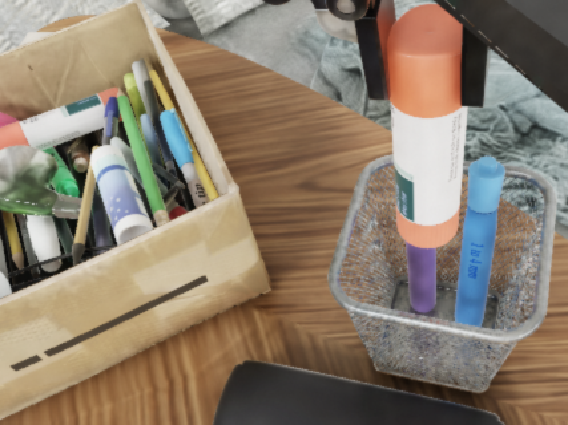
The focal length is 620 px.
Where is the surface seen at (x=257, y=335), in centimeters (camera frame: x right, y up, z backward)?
(-1.7, -8.1, -40.7)

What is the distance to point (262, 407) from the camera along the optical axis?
0.338 m

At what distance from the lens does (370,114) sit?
3.602ft

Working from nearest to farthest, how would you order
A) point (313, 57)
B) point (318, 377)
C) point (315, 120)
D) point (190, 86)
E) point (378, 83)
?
point (378, 83) → point (318, 377) → point (315, 120) → point (190, 86) → point (313, 57)

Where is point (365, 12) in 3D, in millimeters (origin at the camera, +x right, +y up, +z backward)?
(22, 54, -167)

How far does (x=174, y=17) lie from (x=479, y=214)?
47.69 inches

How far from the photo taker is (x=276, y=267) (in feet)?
1.436

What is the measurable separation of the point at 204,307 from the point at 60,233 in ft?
0.371

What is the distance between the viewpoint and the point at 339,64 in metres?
1.185

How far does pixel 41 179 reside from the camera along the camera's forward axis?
0.431m

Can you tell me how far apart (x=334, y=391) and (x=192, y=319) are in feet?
0.394

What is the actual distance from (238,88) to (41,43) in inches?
6.67

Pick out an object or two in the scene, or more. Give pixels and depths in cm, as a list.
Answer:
- mesh bin [409,324]: 27.7 cm
- orange capped glue stick [61,132]: 48.1 cm
- blue glue stick [113,195]: 39.5 cm

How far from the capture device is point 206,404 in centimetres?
38.4

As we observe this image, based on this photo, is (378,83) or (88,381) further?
(88,381)

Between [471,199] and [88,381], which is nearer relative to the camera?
[471,199]

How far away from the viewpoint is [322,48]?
124.9 centimetres

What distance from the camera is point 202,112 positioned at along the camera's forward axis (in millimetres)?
556
